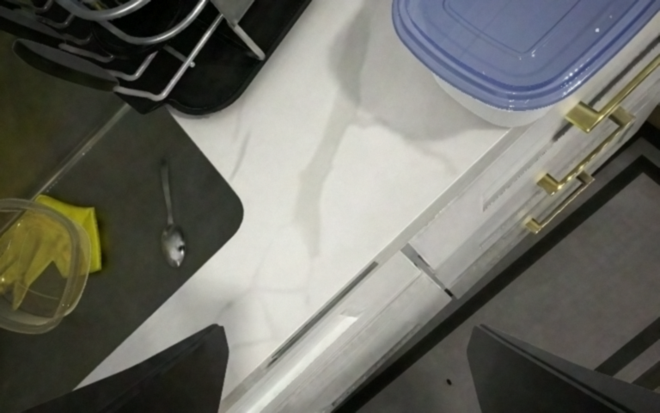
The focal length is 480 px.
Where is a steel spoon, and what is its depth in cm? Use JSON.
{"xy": [177, 243], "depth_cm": 62.9}
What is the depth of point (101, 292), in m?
0.660
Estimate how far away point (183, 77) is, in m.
0.390
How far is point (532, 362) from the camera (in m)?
0.084
